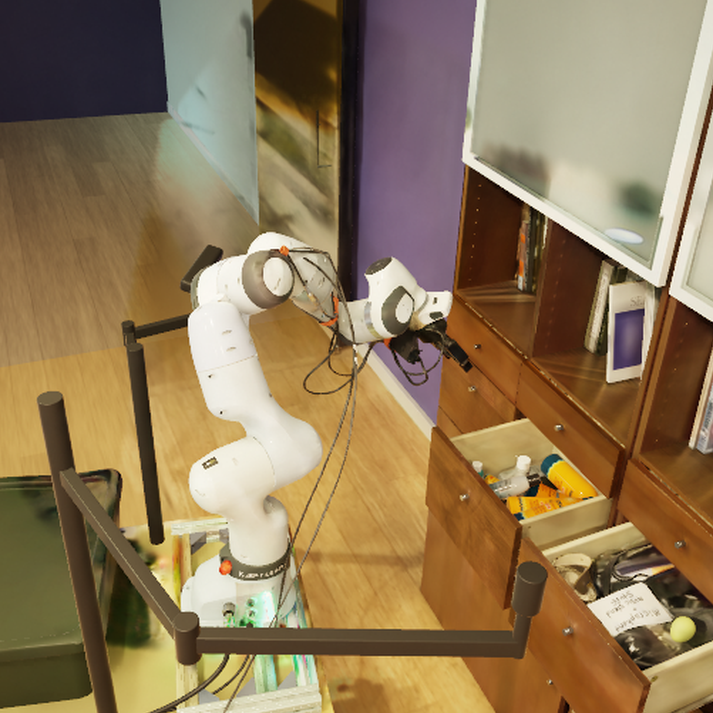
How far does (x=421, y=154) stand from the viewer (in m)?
3.07

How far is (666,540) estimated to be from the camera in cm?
152.7

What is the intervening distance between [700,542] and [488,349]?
2.373ft

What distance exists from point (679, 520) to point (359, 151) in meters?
2.50

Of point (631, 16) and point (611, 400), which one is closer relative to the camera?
point (631, 16)

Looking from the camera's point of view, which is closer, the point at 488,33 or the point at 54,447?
the point at 54,447

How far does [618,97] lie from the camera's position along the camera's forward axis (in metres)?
1.43

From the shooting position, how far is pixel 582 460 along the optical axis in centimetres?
173.1

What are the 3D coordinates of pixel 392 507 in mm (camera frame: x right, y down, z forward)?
(131, 551, 3076)

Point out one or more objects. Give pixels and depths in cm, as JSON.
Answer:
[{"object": "open drawer", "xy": [567, 622], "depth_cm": 147.9}, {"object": "glass door", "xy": [595, 10], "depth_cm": 144.4}]

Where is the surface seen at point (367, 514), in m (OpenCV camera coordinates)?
(0.043, 0.569, 3.041)

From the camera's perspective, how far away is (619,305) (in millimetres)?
1742

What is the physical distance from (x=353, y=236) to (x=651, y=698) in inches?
108.46

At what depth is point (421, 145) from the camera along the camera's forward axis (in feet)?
10.02

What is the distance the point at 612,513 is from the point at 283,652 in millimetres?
985

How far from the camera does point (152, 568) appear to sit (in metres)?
1.81

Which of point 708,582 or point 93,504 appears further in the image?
point 708,582

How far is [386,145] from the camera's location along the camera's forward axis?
3.34 m
